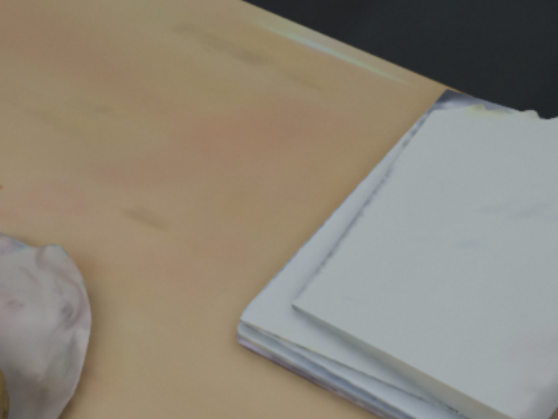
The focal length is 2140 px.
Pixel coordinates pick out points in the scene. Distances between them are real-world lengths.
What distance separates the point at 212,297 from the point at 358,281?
0.458 ft

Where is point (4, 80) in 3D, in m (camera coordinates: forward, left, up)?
(2.041, 0.263, 0.124)

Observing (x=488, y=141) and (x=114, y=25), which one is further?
(x=114, y=25)

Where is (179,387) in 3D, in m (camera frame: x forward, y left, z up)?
(1.760, 0.082, -0.147)

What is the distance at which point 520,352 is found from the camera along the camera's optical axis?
1655 mm

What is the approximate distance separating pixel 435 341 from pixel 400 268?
3.57 inches

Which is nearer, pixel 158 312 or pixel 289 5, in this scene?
pixel 158 312

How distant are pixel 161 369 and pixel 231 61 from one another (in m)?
0.368

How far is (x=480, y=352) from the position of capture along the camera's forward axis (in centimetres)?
166.6

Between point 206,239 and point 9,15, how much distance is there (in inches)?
14.95

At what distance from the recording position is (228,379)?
1.759 meters

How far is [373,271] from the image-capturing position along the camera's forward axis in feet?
5.772

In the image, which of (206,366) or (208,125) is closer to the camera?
(206,366)

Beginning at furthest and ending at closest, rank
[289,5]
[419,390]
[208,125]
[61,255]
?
1. [289,5]
2. [208,125]
3. [61,255]
4. [419,390]

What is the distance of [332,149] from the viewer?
6.305ft

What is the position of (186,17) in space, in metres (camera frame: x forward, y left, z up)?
(2.067, 0.090, 0.186)

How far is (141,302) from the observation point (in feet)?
5.995

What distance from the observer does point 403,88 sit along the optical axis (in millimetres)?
1963

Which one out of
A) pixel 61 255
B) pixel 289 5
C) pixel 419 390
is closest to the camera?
pixel 419 390

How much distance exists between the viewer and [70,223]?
1902 mm

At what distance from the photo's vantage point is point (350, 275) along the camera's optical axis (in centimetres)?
176.3

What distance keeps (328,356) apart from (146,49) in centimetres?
45.1

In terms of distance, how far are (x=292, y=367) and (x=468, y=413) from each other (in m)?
0.168
